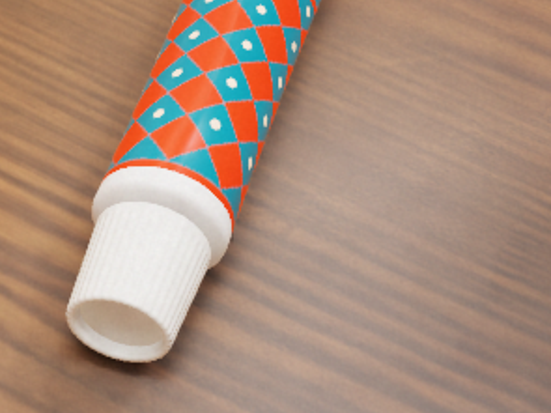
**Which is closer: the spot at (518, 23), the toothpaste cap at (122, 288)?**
the toothpaste cap at (122, 288)

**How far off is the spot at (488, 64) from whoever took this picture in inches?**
8.6 inches

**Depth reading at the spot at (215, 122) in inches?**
6.7 inches

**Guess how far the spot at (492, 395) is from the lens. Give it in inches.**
6.7 inches

